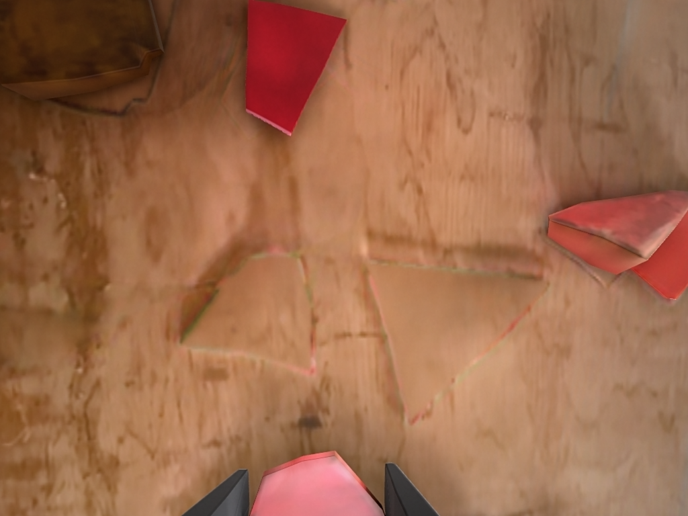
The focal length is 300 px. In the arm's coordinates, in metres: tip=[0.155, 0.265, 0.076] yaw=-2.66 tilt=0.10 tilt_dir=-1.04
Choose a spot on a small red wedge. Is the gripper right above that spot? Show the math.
Small red wedge: pixel (609, 224)
Where the gripper would land: (324, 422)
Gap right in the image ≈ 0.107 m
Gap up in the image ≈ 0.081 m
Image right, in the arm's axes = (cos(yaw), sin(yaw)) = (cos(-2.66), sin(-2.66)) = (-0.886, -0.463)
Image up, in the arm's axes = (-sin(yaw), cos(yaw)) = (0.463, -0.886)
Move = gap right × image right + gap up × image up = 0.107 × (-0.886, -0.463) + 0.081 × (0.463, -0.886) = (-0.057, -0.121) m
New position = tip + move = (0.155, 0.265) + (-0.057, -0.121) = (0.098, 0.144) m
Length of the move = √((-0.057)² + (-0.121)²) = 0.134 m
Lined up (within 0.02 m)? 0.134 ≥ 0.02, so no
